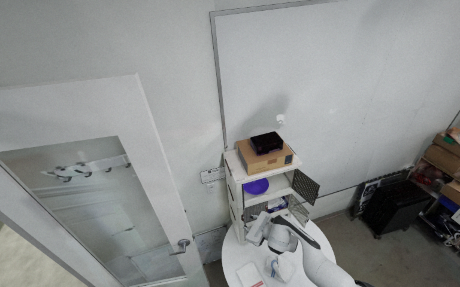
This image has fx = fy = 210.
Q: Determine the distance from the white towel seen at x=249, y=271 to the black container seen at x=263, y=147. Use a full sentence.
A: Taking depth into account, the white towel seen at x=249, y=271 and the black container seen at x=263, y=147 are 1.03 metres apart.
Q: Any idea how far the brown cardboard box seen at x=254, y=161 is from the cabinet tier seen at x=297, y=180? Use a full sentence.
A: The direct distance between the brown cardboard box seen at x=254, y=161 and the cabinet tier seen at x=297, y=180 works out to 0.38 metres.
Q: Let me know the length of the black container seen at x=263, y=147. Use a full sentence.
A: Measured along its longest side, the black container seen at x=263, y=147 is about 0.20 metres.
